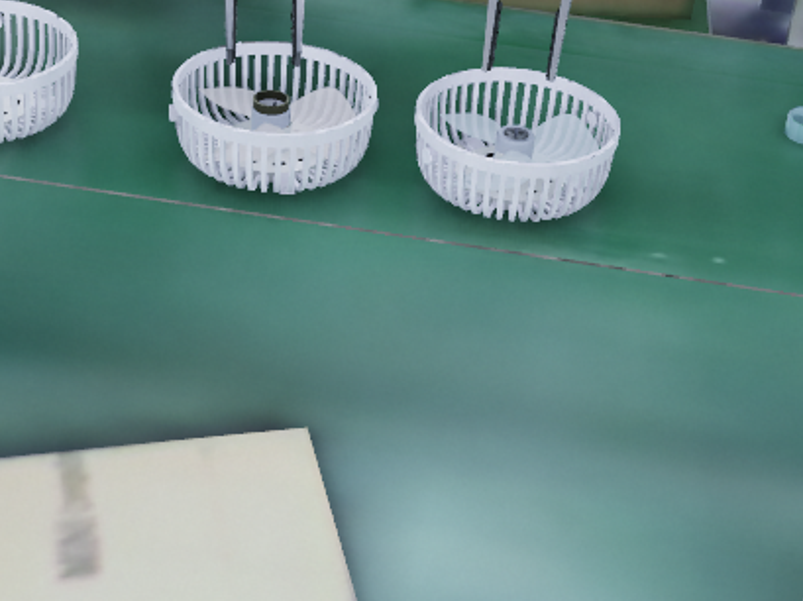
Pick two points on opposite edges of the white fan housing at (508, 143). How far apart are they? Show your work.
Real size ≈ 15.0 cm
Edges: (416, 132), (612, 156)
Size in pixels = √((612 - 416)² + (156 - 132)²) = 197 px
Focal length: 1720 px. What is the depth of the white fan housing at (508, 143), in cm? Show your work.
Depth = focal length × real size / size in pixels = 1720 × 15.0 / 197 = 131.0 cm
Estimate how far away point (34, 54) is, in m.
1.480
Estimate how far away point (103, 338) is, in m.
1.157
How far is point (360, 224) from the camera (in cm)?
129.7
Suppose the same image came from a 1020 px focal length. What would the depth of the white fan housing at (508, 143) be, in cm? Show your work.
Depth = focal length × real size / size in pixels = 1020 × 15.0 / 197 = 77.7 cm
